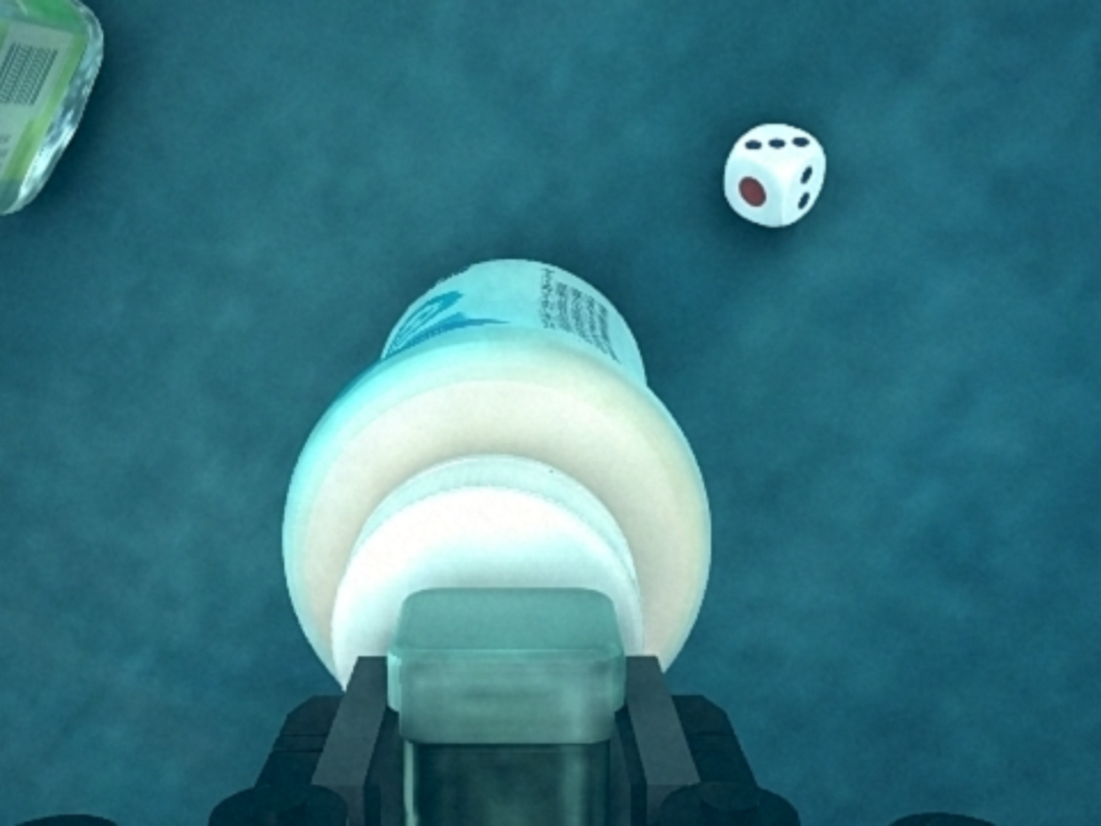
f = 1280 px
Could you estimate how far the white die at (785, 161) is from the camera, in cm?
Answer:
The depth is 28.8 centimetres.
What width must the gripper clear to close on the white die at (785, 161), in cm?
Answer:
It's about 2.3 centimetres across.
